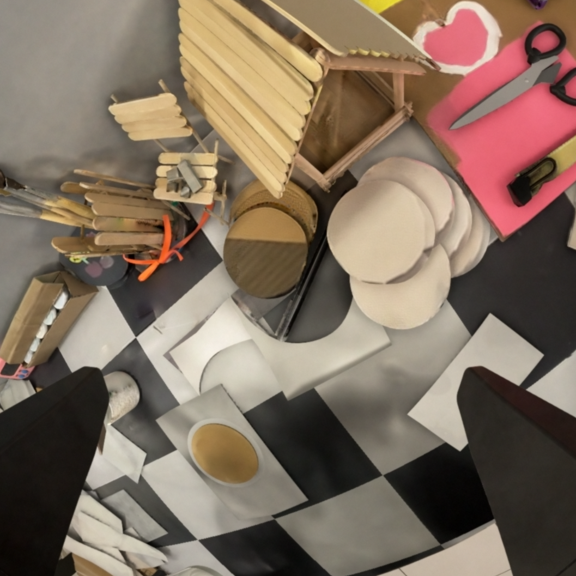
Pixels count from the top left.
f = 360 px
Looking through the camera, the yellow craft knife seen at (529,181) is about 0.22 m away.
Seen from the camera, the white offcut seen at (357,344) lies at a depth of 0.30 m.
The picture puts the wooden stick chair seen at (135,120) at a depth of 0.22 m.
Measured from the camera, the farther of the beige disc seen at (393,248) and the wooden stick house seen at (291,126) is the beige disc.
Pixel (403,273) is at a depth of 0.25 m.
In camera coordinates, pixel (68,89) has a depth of 0.17 m.
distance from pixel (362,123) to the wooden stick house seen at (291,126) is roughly 0.14 m
